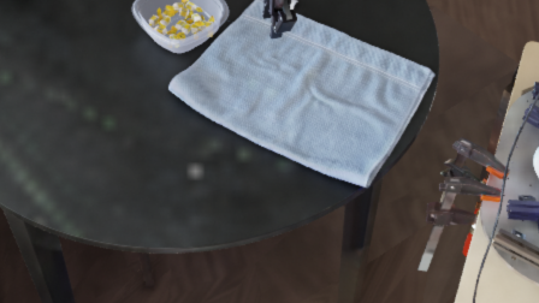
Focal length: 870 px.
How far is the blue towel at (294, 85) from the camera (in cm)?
175.2
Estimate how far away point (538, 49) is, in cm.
180.6
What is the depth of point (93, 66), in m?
1.742
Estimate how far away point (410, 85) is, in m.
1.705
